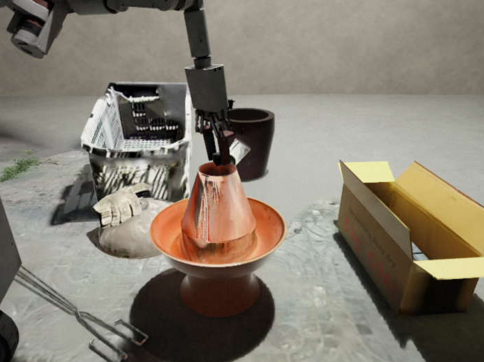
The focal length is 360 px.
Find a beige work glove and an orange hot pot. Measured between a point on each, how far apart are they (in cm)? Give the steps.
Beige work glove: at (109, 215), depth ≈ 110.4 cm
Orange hot pot: at (222, 225), depth ≈ 77.3 cm
Offset across the image ≈ 35.4 cm
Depth offset = 110.4 - 77.3 = 33.1 cm
Straight-line distance = √(offset across the image² + depth offset²) = √(35.4² + 33.1²) = 48.5 cm
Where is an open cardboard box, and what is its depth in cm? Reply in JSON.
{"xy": [368, 216], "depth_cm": 97.7}
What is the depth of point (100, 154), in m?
1.173
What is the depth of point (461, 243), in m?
0.864
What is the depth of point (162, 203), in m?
1.207
